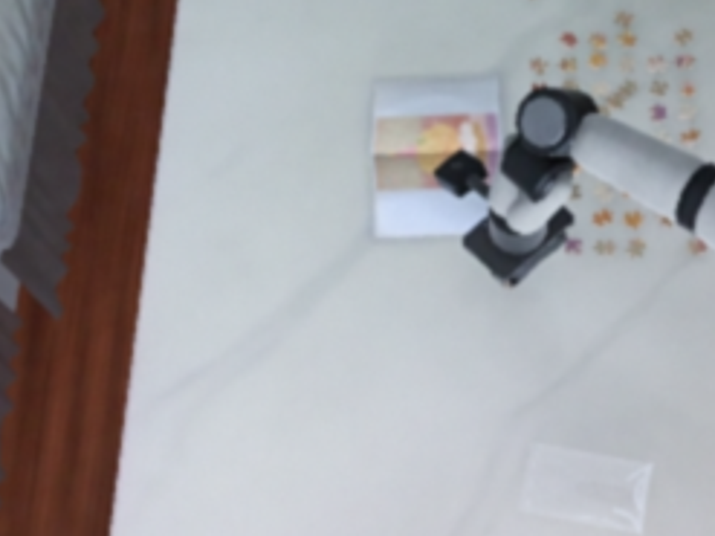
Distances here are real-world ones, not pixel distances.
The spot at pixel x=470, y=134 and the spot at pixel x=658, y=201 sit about 0.5 m from each other.
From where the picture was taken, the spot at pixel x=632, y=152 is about 1.4 m away.
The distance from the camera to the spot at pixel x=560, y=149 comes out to 1.4 m.
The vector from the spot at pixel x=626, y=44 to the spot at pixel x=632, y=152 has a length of 0.5 m.
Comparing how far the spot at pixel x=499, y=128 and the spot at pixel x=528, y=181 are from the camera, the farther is the spot at pixel x=499, y=128.
